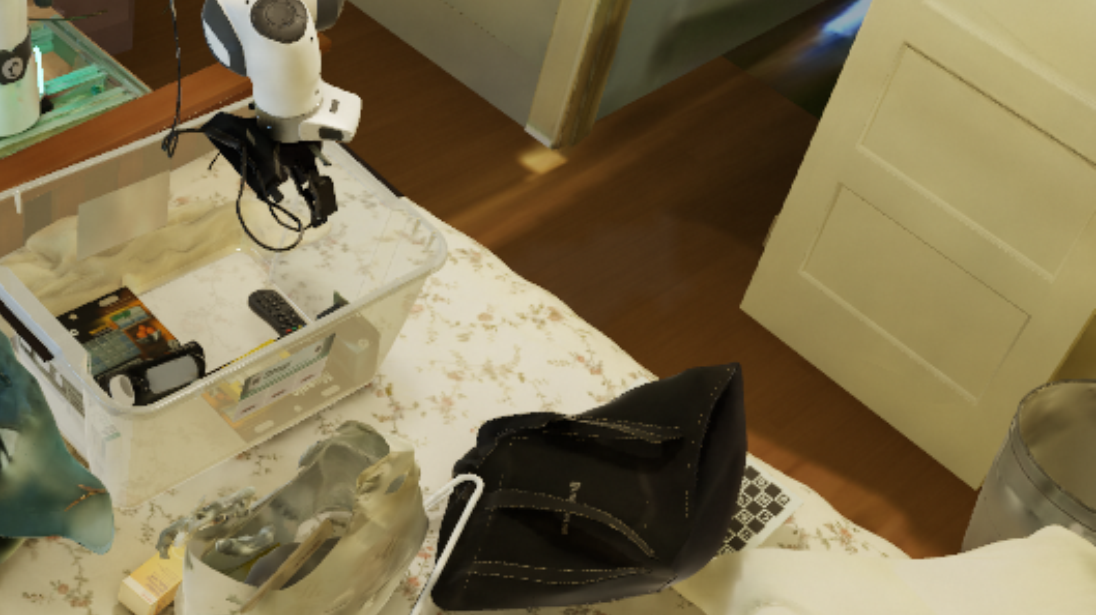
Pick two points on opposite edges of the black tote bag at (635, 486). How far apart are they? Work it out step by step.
Real size ≈ 36.4 cm
Opposite edges: (466, 519), (745, 466)
Size in the image = √((745 - 466)² + (519 - 466)²) = 284 px
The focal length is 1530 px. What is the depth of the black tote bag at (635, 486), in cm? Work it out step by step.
Distance = focal length × real size / size in the image = 1530 × 36.4 / 284 = 196.1 cm
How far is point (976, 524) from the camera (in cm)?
296.1
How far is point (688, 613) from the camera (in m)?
2.034
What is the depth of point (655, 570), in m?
1.858
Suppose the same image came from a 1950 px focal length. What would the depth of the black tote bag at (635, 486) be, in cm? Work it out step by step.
Distance = focal length × real size / size in the image = 1950 × 36.4 / 284 = 249.9 cm
